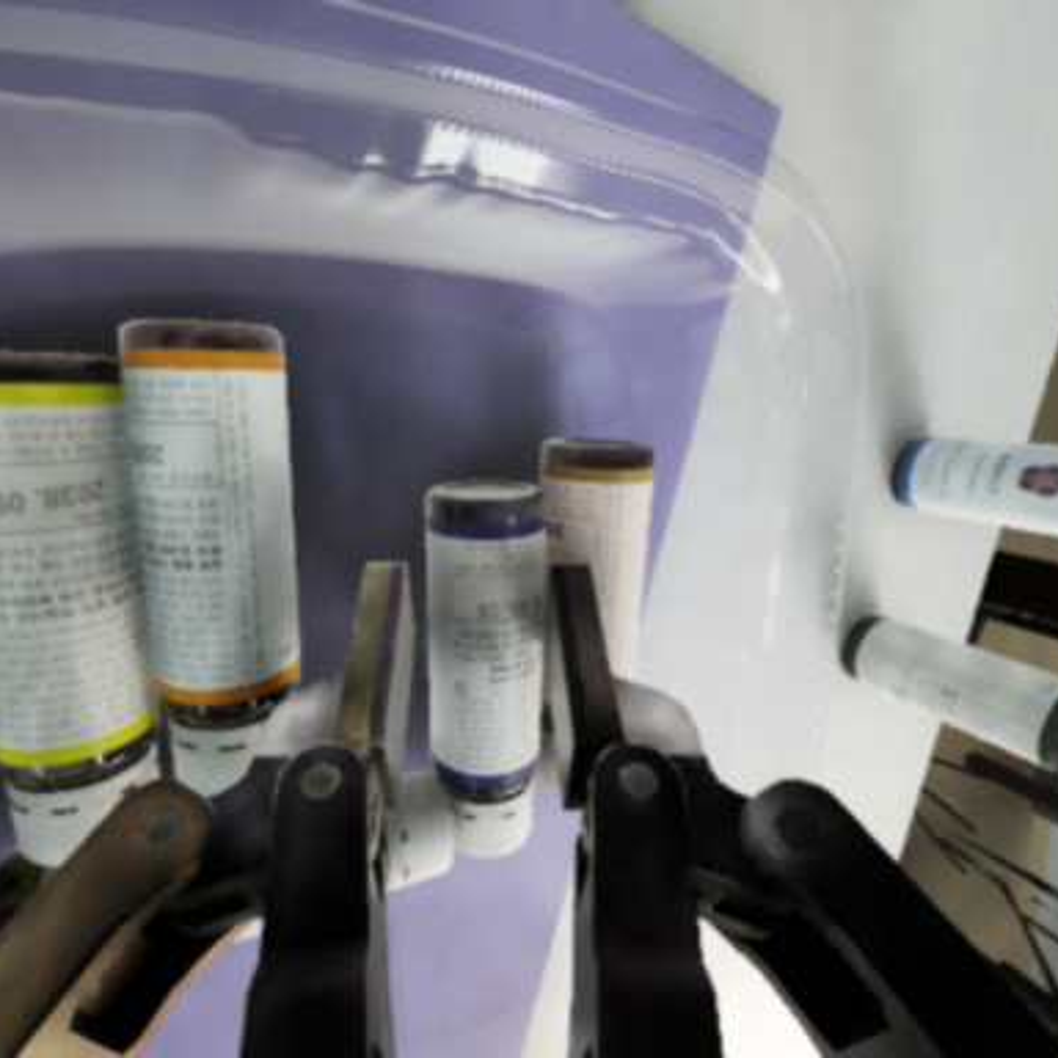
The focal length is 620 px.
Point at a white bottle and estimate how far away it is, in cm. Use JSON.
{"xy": [478, 684], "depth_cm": 12.2}
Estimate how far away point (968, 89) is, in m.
0.178
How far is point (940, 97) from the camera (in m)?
0.174
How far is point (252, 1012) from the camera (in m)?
0.060
